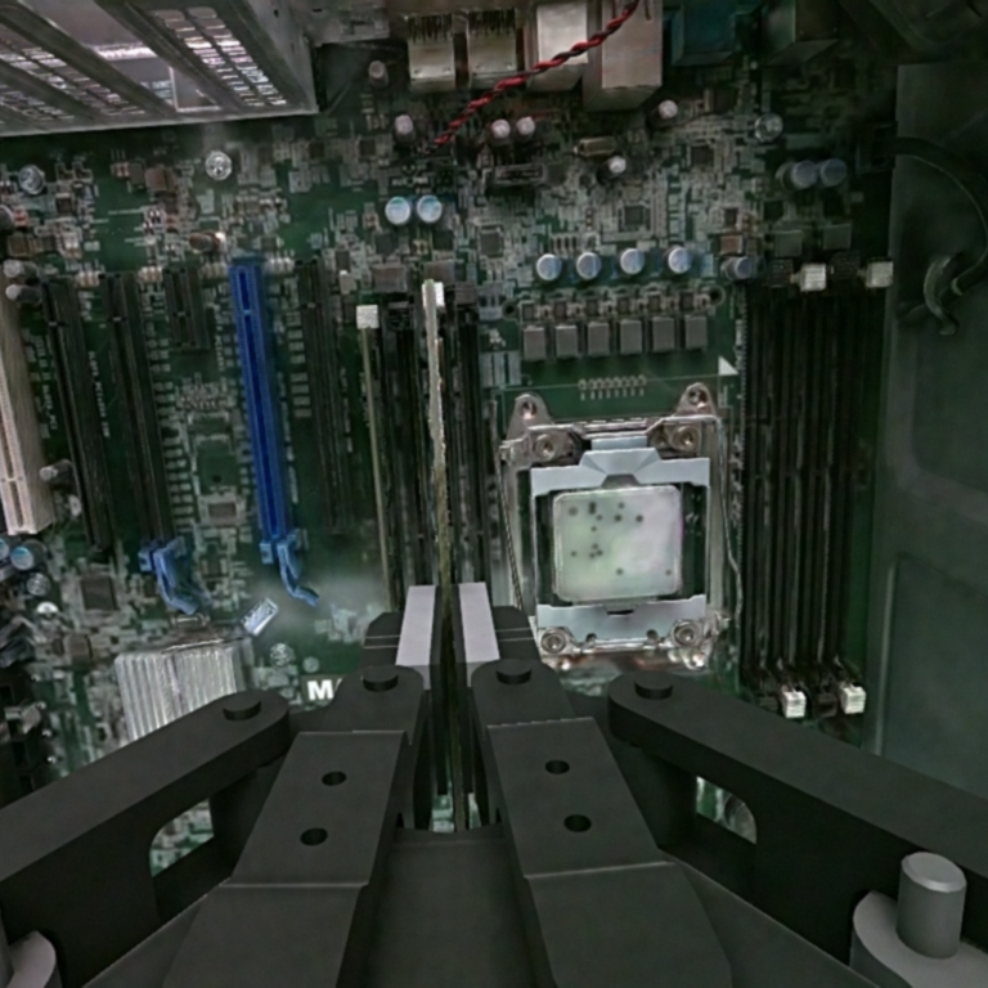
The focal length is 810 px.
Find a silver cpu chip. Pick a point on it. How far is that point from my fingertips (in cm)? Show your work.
Where the fingertips would meet: at (450, 646), depth: about 15.1 cm
Silver cpu chip: at (625, 566), depth: about 27.4 cm
Forward = object depth - fingertip depth = 27.4 - 15.1 = 12.3 cm
Right of the fingertips: about 6.0 cm
Down from the fingertips: about -0.4 cm
Straight-line distance = sqrt(forward^2 + right^2 + down^2) = sqrt(12.3^2 + 6.0^2 + (-0.4)^2) = 13.7 cm
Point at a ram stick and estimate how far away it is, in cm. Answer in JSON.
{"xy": [385, 535], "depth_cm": 24.5}
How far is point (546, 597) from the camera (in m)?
0.281
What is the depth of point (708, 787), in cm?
30.4
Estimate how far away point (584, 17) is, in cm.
21.5
